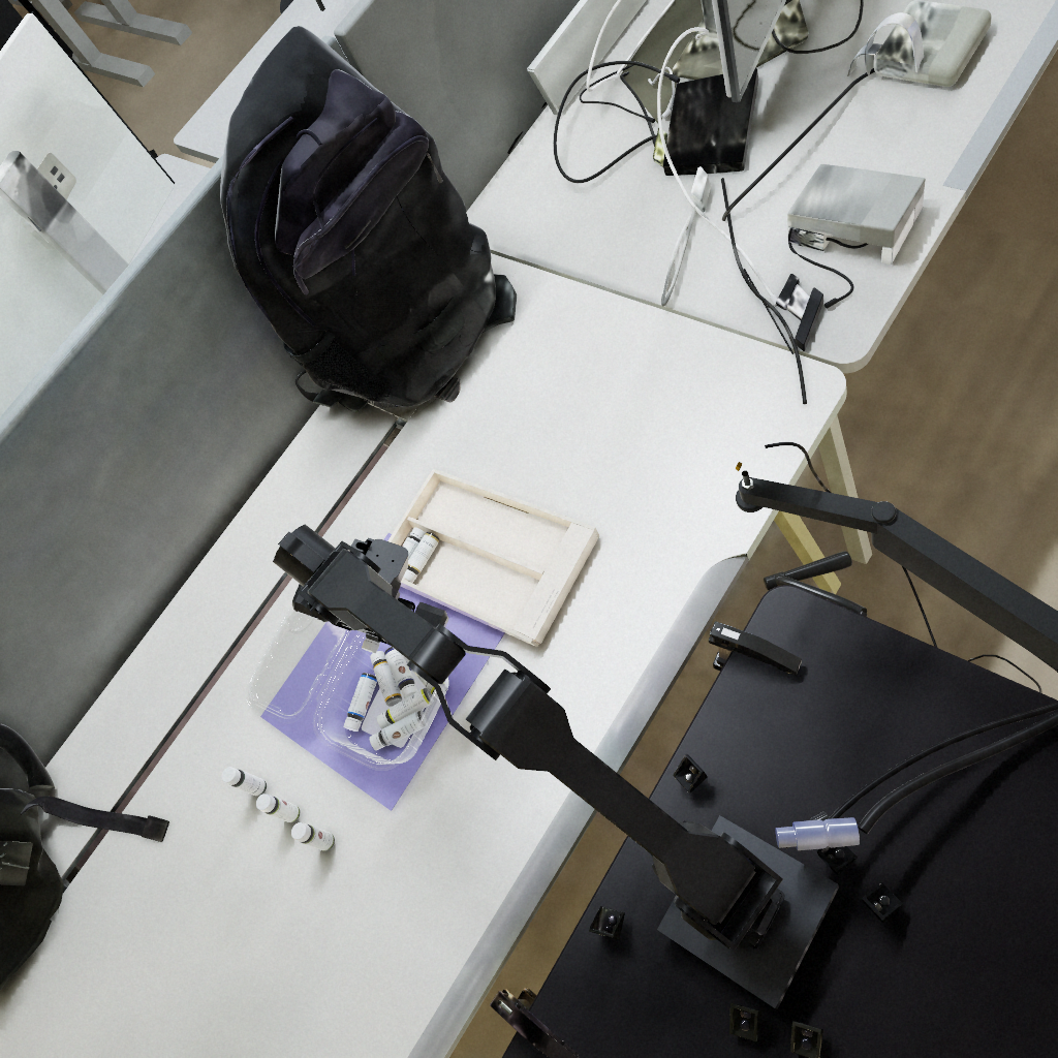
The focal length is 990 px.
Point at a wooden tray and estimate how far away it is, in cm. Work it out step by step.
Pixel: (527, 549)
Opposite edges: (460, 612), (512, 497)
Apparent size = √((512 − 460)² + (612 − 497)²) = 126 px
Real size ≈ 18.5 cm
Distance = focal length × real size / apparent size = 990 × 18.5 / 126 = 145.4 cm
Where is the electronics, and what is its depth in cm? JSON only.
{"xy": [941, 45], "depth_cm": 153.6}
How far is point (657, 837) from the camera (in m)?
0.930
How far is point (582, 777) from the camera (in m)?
0.914
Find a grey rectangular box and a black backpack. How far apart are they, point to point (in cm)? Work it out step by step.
Grey rectangular box: at (849, 213), depth ≈ 141.1 cm
Black backpack: at (327, 206), depth ≈ 131.5 cm
Gap across the image ≈ 72.6 cm
Depth gap = 141.1 − 131.5 = 9.6 cm
Distance = √(gap across the image² + depth gap²) = √(72.6² + 9.6²) = 73.2 cm
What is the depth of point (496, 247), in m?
1.693
